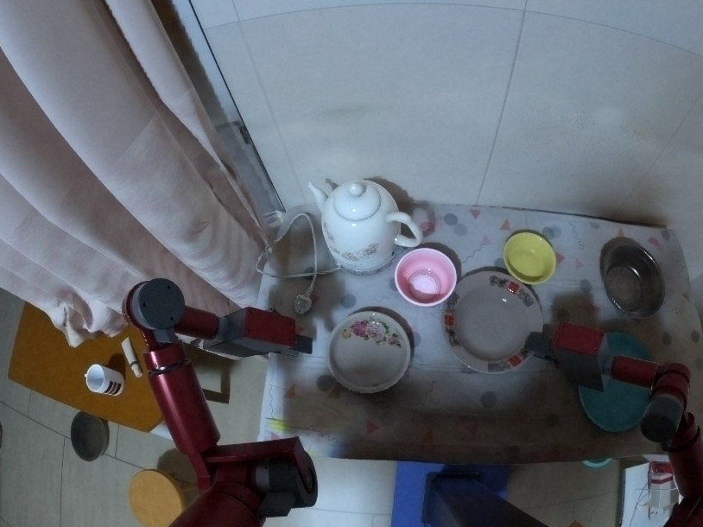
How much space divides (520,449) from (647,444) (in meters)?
0.311

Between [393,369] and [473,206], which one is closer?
[393,369]

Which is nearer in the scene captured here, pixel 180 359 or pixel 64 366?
pixel 180 359

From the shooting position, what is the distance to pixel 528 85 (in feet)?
1.589

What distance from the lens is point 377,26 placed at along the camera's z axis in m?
0.426

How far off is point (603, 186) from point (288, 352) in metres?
0.766

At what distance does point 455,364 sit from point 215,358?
45.11 inches

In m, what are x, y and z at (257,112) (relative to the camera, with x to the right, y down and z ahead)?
(-0.167, -0.267, 0.589)

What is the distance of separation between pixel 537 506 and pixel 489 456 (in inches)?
34.84

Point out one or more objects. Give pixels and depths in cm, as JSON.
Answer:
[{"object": "dark bowl", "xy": [630, 267], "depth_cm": 66.6}, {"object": "white power cord", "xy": [301, 304], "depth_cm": 70.8}, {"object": "yellow bowl", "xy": [532, 252], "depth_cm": 71.6}, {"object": "white rose pattern plate", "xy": [363, 337], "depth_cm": 68.3}, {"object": "white ceramic kettle", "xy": [374, 236], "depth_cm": 63.7}]

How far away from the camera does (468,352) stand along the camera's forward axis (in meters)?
0.628

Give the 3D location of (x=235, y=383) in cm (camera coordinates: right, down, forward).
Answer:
(-48.3, 50.0, 139.7)

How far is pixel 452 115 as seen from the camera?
0.568 metres

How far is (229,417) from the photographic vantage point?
1.335 metres

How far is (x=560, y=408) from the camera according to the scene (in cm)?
57.6

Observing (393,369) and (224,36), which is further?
(393,369)

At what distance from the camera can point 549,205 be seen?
2.531 feet

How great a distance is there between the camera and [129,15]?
1.065ft
